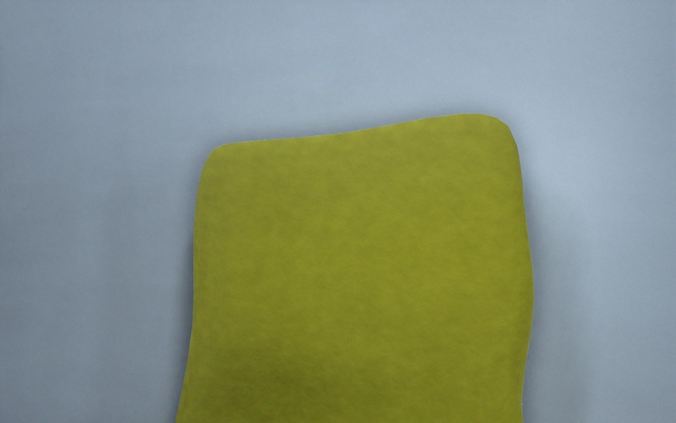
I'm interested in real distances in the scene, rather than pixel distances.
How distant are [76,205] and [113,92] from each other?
0.99 inches

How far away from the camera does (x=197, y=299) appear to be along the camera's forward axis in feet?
0.392

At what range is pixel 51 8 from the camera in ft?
0.519

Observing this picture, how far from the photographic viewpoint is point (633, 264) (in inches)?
5.38

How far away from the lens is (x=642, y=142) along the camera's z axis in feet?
0.470

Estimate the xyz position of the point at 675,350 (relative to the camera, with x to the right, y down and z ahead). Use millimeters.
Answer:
(61, 25, 132)

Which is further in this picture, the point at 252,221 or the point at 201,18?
the point at 201,18

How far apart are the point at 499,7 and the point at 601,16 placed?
0.83 inches

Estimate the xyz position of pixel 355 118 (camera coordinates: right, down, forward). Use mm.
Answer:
(4, -19, 148)

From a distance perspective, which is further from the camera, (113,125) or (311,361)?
(113,125)

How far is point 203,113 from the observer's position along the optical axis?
14.9 centimetres

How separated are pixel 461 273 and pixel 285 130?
0.051 m

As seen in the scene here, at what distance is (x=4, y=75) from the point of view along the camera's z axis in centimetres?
15.4

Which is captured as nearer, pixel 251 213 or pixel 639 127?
pixel 251 213

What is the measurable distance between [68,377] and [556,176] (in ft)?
0.330

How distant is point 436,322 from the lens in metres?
0.115

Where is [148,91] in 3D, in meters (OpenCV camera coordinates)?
(-0.039, -0.025, 0.151)

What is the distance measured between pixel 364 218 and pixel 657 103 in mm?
69

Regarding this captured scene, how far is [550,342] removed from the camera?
0.133 m

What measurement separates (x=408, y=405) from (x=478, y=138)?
45 millimetres

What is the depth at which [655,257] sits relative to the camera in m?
0.137
